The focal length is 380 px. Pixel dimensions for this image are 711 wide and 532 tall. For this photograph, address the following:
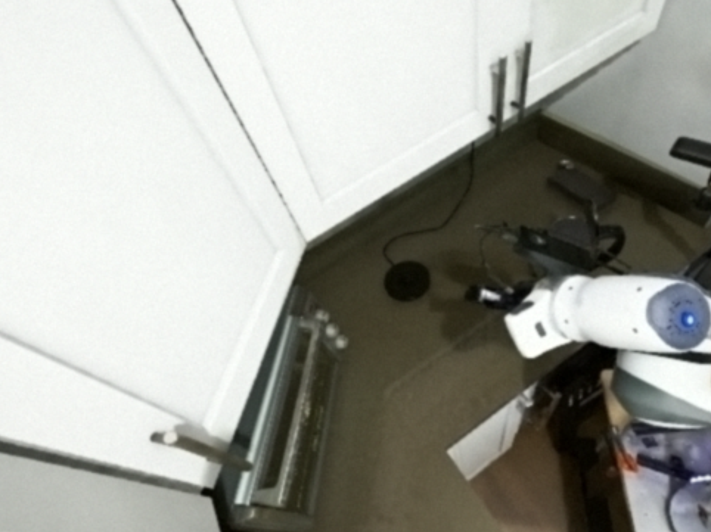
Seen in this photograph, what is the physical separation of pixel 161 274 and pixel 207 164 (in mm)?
147

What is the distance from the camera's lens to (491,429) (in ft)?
3.639

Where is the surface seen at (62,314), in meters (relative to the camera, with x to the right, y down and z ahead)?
(-0.239, 0.040, 0.323)

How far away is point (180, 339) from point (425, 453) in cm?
63.7

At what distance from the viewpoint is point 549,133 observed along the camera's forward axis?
50.62 inches

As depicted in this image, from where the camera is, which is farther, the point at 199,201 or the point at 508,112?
the point at 508,112

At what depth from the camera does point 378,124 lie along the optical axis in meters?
0.629

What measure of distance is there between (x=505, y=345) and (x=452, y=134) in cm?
53.9

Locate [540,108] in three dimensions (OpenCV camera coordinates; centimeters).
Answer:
(63.8, -54.2, 129.4)

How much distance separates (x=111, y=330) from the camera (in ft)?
1.193

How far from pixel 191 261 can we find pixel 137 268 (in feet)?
0.233

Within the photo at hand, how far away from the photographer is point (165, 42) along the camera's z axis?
0.393 meters

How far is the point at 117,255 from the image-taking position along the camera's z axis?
0.366 metres

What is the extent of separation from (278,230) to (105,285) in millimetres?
285

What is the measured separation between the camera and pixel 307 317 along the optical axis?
0.843 metres

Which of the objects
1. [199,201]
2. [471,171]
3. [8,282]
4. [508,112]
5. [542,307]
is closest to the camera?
[8,282]

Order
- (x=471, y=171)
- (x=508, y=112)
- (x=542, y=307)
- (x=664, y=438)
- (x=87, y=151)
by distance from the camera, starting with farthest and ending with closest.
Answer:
(x=471, y=171) > (x=664, y=438) > (x=508, y=112) > (x=542, y=307) > (x=87, y=151)

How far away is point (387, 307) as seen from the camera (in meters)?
1.100

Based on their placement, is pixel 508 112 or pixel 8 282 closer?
pixel 8 282

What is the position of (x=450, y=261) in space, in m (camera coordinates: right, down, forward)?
(0.287, -0.014, 1.139)

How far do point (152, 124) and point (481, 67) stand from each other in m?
0.533

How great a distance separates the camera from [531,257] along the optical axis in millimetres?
540

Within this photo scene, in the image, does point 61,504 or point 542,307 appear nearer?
point 61,504
